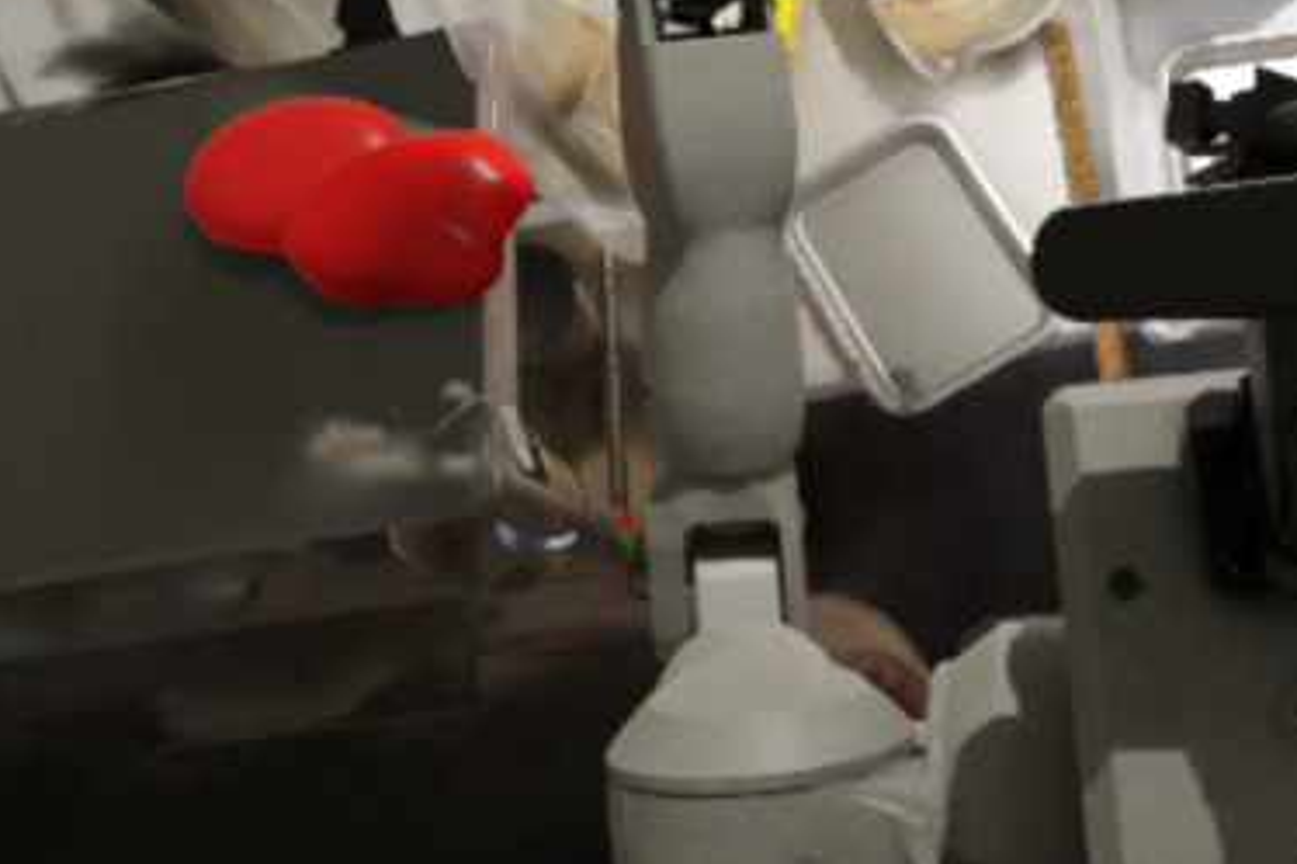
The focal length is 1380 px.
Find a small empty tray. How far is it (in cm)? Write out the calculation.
Position in the image: (924, 317)
Edge pixels: (825, 315), (1008, 209)
Apparent size = √((1008 - 825)² + (315 - 209)²) = 211 px
True size ≈ 18.4 cm
Depth = focal length × true size / apparent size = 1380 × 18.4 / 211 = 120.3 cm
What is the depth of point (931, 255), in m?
1.225
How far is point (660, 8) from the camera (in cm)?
81.2
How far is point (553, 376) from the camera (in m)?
1.337
